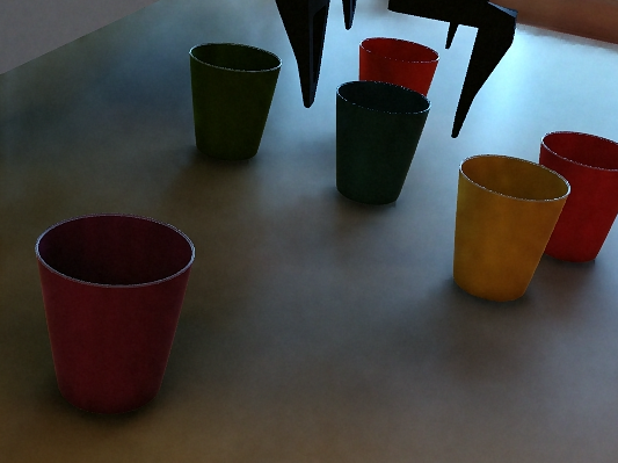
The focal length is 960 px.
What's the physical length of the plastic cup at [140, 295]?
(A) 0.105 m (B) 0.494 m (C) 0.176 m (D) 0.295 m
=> A
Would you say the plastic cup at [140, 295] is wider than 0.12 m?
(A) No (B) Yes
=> A
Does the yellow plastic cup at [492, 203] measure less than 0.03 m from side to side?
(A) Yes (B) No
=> B
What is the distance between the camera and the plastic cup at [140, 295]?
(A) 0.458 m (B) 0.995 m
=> A
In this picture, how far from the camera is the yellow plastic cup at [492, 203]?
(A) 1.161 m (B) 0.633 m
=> B
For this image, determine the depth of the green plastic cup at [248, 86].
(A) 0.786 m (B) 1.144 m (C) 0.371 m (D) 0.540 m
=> A
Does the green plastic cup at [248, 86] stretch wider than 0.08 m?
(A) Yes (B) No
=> B
